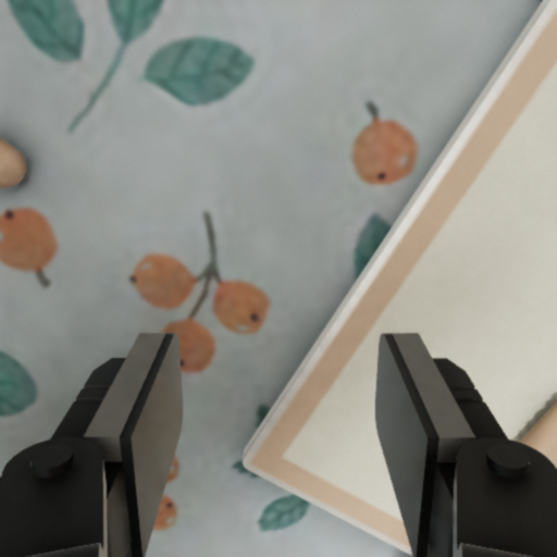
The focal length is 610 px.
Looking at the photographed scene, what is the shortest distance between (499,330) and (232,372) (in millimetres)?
104

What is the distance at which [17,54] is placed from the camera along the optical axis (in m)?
0.203

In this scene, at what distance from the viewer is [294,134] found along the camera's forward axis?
0.692 feet

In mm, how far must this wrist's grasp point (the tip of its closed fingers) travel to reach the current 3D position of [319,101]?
122

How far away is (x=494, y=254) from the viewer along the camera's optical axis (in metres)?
0.216

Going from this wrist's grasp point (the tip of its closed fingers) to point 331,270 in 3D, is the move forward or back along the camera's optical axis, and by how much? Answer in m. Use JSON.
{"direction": "forward", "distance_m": 0.111}

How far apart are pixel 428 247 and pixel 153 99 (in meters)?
0.108

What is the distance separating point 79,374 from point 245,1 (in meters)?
0.153

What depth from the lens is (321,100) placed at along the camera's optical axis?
20.7 cm

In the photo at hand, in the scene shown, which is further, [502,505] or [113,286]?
[113,286]

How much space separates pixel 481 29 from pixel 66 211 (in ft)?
0.511

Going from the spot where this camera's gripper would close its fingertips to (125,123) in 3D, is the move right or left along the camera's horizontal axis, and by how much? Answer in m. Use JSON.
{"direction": "left", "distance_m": 0.053}

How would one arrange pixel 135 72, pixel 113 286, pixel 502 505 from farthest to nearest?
pixel 113 286 > pixel 135 72 > pixel 502 505

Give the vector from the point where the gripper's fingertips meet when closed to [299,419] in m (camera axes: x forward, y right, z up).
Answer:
(0.123, 0.008, -0.034)

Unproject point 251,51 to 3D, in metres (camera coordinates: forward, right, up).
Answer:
(0.202, -0.009, 0.075)

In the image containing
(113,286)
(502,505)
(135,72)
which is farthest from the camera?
(113,286)

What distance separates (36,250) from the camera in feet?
0.744

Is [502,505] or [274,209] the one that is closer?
[502,505]

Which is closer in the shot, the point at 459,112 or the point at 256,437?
the point at 459,112

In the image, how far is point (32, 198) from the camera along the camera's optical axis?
0.220 meters

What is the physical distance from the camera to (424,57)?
0.202m

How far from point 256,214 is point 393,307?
60 millimetres

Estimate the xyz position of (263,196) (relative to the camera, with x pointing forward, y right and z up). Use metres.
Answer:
(0.218, -0.005, 0.029)

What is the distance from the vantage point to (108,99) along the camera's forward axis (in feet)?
0.681

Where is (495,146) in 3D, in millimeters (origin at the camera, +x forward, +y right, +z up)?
(203, 72, 44)

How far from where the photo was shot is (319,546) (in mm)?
273

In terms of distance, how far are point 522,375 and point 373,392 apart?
5.7cm
